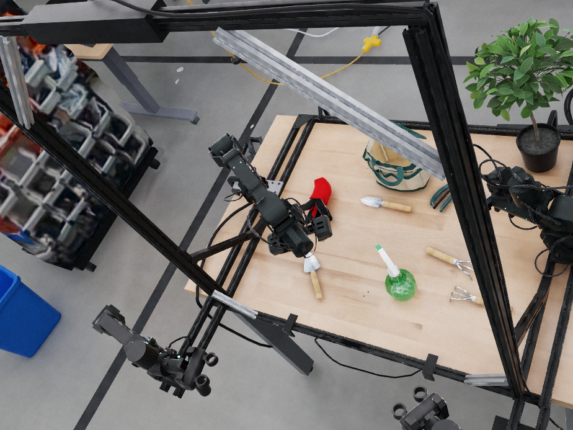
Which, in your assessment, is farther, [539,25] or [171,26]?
[539,25]

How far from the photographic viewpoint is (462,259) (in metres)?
1.516

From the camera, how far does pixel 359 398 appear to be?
2.337m

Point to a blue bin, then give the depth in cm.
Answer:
[12,289], 295.3 cm

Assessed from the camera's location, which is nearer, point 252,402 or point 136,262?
point 252,402

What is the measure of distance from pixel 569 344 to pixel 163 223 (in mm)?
2520

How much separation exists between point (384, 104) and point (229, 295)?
6.091ft

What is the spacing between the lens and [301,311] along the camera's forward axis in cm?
162.5

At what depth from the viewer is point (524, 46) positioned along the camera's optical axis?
132.6cm

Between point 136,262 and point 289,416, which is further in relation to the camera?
point 136,262

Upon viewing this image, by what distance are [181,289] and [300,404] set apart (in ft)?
3.186

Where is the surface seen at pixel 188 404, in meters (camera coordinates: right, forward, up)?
(-0.454, 2.641, -0.880)

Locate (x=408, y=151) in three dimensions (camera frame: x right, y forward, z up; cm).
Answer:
(13.8, 63.7, 7.1)

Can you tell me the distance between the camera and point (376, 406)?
2290 mm

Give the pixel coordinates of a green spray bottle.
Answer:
(401,282)

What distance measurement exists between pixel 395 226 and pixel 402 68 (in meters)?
1.904

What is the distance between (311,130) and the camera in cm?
201.7

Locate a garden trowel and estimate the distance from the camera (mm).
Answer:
[310,266], 1695 mm

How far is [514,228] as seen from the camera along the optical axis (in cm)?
150.6

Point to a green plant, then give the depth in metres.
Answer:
(530, 144), 1.527 metres

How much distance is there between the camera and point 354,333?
4.998 feet
